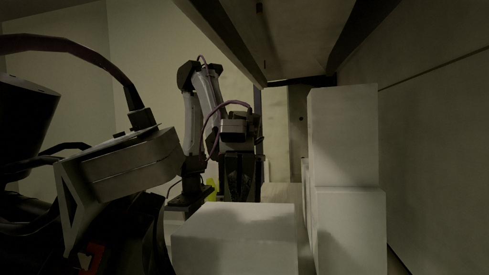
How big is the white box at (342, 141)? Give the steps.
Actual span ≈ 14.7 cm
Endpoints: (342, 85), (343, 186)
Apparent span = √((343 − 342)² + (186 − 85)²) = 101 px
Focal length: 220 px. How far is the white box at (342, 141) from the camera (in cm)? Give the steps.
Depth = focal length × actual span ÷ apparent span = 220 × 14.7 ÷ 101 = 32.0 cm
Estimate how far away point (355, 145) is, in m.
0.312
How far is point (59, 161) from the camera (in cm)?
9.5
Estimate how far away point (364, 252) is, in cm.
29.7
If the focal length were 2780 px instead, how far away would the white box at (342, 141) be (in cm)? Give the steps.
Depth = focal length × actual span ÷ apparent span = 2780 × 14.7 ÷ 101 = 404.6 cm
